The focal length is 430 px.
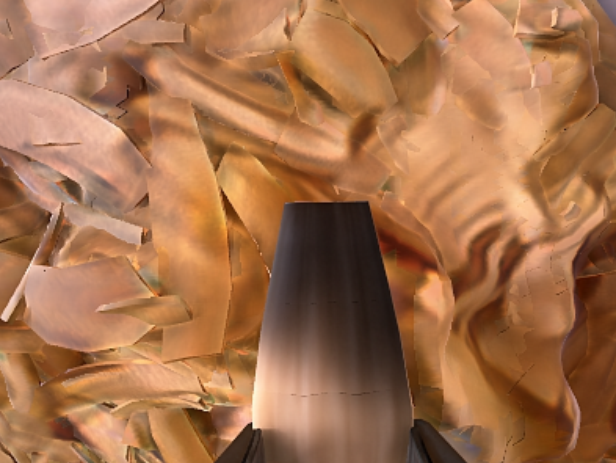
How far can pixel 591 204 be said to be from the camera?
120mm

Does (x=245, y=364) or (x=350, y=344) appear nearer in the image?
(x=350, y=344)

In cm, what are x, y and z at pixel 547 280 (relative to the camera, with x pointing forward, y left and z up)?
(12.5, -7.3, -1.5)

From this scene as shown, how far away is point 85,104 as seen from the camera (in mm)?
124

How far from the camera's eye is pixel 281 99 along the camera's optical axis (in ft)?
0.401

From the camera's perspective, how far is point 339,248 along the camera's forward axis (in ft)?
0.249

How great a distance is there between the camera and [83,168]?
0.419ft

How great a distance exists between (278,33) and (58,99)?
64 mm

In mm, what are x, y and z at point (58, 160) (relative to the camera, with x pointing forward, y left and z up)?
(132, 74, 21)

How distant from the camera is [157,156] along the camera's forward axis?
0.119m

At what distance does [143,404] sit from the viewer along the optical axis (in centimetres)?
14.4

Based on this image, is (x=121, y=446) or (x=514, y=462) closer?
(x=514, y=462)

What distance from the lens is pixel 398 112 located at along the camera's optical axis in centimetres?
12.4

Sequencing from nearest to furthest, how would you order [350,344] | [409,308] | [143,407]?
1. [350,344]
2. [409,308]
3. [143,407]

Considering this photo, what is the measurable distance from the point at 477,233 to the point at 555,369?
46mm

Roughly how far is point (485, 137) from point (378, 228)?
1.60 inches

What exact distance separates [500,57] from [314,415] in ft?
0.323
